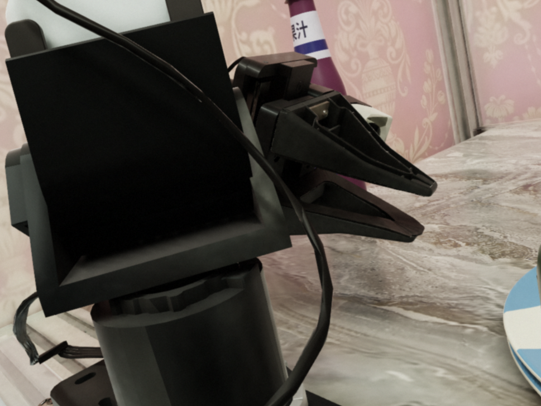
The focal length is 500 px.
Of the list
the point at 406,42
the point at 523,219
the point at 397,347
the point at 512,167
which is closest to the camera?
the point at 397,347

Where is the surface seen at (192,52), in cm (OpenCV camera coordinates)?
(-2.5, -4.8, 15.5)

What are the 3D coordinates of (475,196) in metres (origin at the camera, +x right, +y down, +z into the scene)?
(0.190, -0.007, 0.474)

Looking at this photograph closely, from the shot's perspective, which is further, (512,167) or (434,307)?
(512,167)

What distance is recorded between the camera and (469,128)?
874 millimetres

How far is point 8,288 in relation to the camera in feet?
1.393

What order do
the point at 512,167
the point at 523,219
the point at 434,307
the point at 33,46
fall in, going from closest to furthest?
1. the point at 33,46
2. the point at 434,307
3. the point at 523,219
4. the point at 512,167

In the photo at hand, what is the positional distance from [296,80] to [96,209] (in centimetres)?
13.6

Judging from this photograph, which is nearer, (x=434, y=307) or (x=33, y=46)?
(x=33, y=46)

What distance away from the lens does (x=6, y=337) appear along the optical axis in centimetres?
39.6

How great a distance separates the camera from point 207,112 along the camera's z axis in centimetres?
15.7

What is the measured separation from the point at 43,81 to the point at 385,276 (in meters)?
0.259

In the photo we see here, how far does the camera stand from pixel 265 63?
238mm

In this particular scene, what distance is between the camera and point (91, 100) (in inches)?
5.96

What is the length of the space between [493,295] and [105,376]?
213mm

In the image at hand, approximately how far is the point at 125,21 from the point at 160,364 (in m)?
0.108

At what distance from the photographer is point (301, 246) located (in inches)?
17.58

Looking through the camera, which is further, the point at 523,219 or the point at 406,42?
the point at 406,42

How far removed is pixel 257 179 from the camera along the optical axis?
16.6 cm

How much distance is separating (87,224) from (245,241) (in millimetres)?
53

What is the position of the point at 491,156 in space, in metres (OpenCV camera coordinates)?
(0.266, -0.056, 0.616)

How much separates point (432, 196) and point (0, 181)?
1.333 ft

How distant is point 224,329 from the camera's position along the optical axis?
15.4cm
